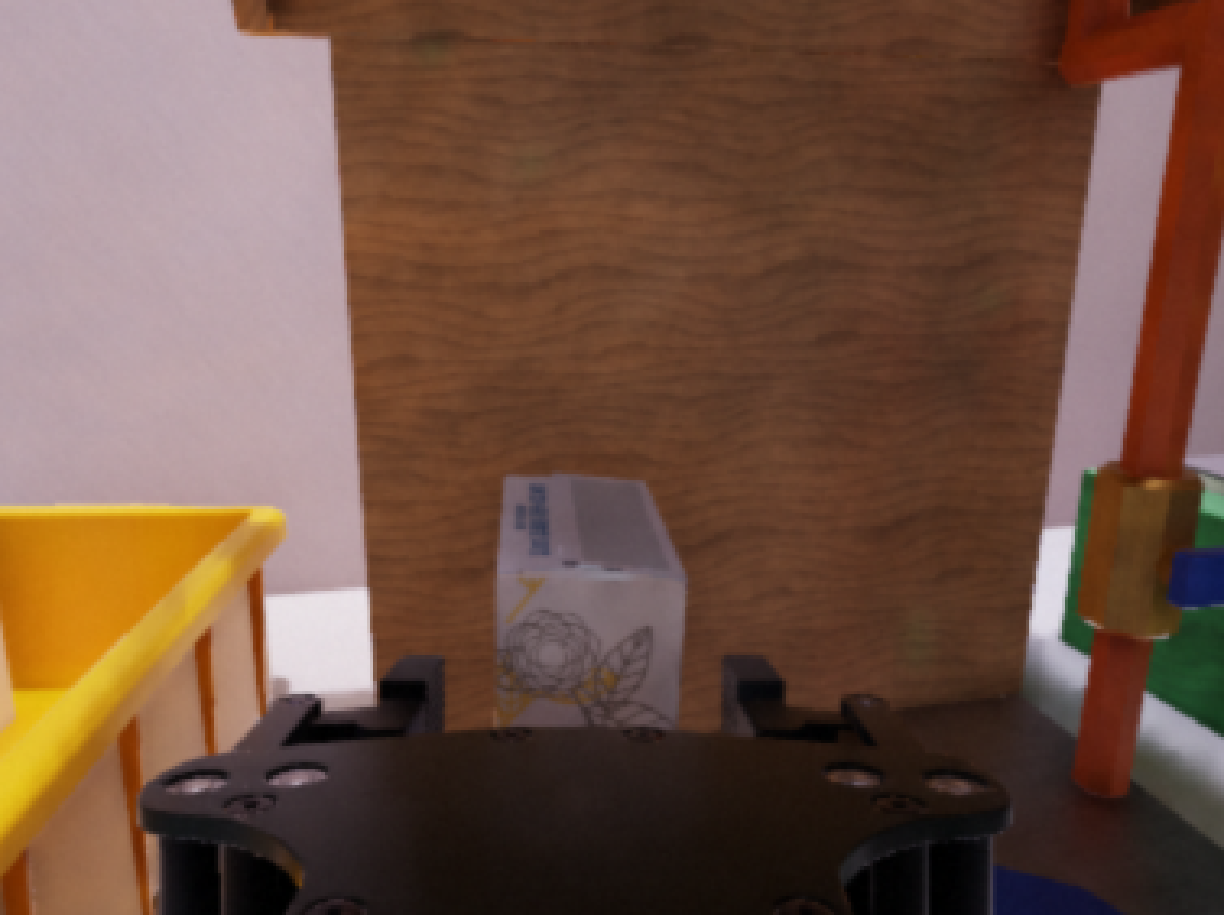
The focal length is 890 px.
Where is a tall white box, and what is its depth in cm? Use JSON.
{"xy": [566, 543], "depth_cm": 16.9}
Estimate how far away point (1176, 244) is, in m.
0.217
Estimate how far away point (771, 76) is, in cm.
24.0
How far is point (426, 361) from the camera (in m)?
0.240
